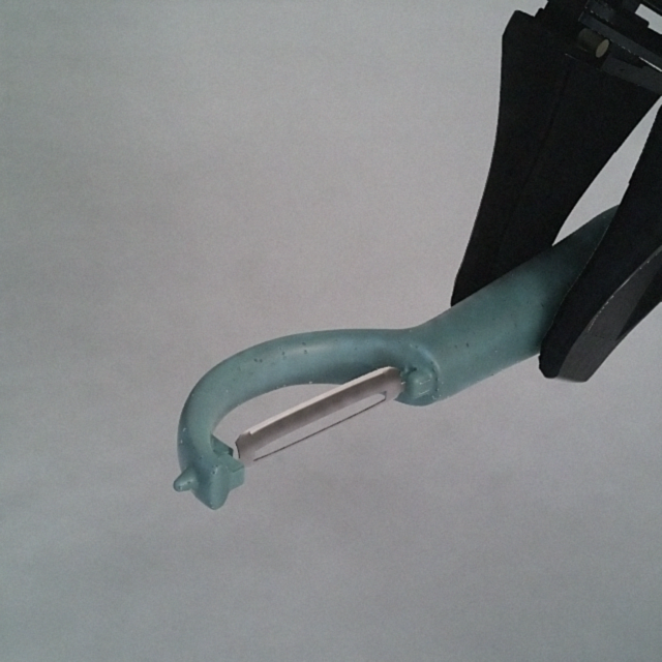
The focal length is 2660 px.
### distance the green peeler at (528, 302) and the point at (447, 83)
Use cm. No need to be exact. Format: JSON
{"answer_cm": 31}

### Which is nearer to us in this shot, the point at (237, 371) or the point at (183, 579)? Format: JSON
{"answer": "point at (237, 371)"}

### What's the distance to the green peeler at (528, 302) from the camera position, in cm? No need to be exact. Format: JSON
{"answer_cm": 62}

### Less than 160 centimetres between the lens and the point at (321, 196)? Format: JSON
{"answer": true}

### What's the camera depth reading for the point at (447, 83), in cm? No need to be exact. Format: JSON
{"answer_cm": 92}

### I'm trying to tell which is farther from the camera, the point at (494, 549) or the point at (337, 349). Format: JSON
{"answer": "point at (494, 549)"}

